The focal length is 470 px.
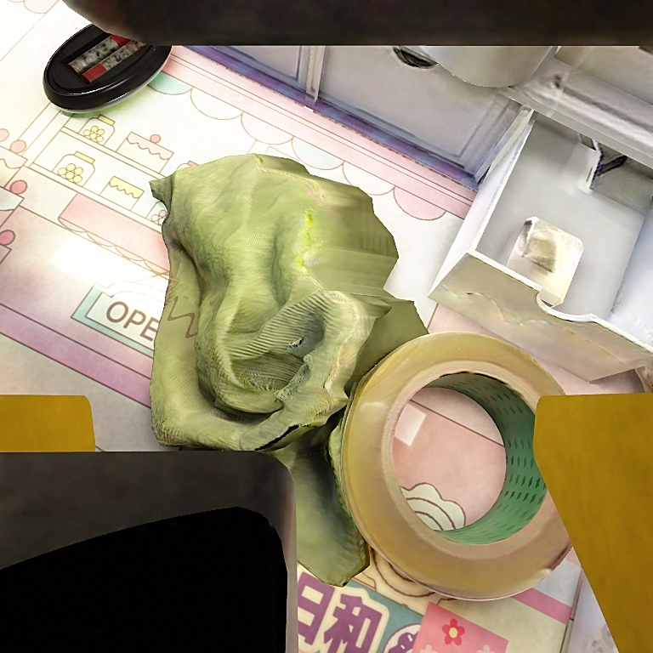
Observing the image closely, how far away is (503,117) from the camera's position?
253 millimetres

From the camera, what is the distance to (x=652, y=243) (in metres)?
0.276

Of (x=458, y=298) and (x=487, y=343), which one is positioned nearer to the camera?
(x=487, y=343)

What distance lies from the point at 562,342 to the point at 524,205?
9.5 cm

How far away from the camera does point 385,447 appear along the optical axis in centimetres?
20.5

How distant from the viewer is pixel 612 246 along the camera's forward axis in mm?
292

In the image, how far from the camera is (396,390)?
0.214 meters

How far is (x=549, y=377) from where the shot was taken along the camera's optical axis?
0.226m

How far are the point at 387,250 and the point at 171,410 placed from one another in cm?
14.9

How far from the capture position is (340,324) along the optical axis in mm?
193

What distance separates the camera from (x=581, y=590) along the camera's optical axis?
0.238 meters

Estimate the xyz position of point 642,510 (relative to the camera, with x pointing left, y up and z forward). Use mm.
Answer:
(-45, -26, 67)

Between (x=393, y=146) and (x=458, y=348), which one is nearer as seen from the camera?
(x=458, y=348)

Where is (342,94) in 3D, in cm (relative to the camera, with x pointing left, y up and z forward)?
(-1.0, 14.3, 28.9)

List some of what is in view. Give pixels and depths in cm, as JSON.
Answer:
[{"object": "green cloth", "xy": [251, 253], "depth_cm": 22.7}]

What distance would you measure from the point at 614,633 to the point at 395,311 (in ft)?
0.569

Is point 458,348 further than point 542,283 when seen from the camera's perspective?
No

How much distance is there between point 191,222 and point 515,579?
0.222 metres
